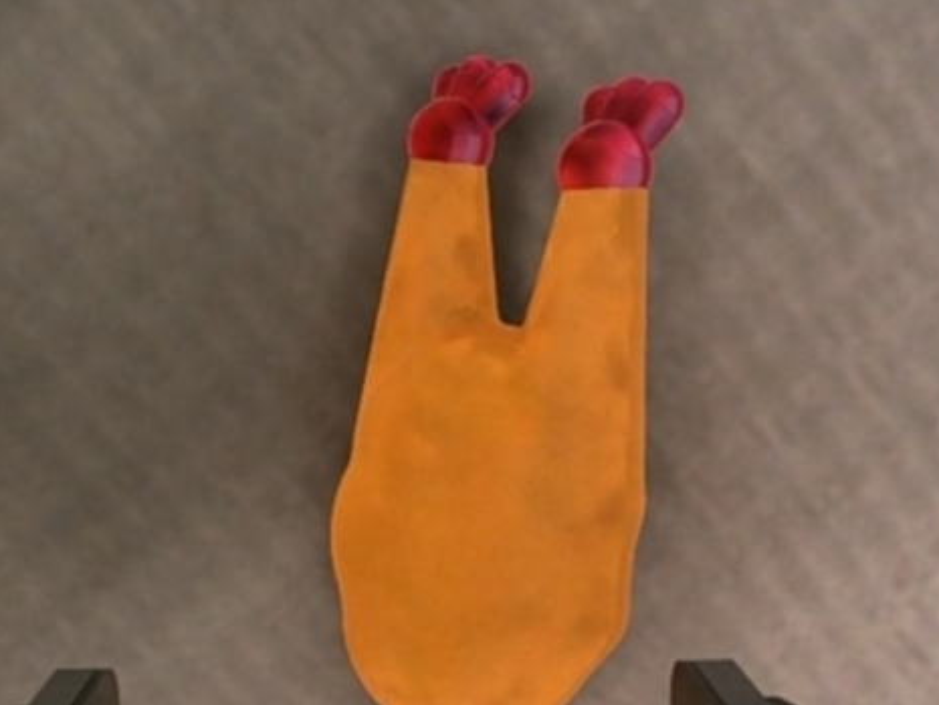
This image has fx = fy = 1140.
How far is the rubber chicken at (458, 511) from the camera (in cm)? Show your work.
Actual size ≈ 4.3 cm
Endpoints: (337, 494), (637, 538)
Apparent size = √((637 − 337)² + (538 − 494)²) = 303 px
Distance from the camera = focal length × actual size / apparent size = 1140 × 4.3 / 303 = 16.2 cm
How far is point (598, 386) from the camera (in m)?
0.152
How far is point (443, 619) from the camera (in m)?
0.157
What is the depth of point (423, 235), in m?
0.167
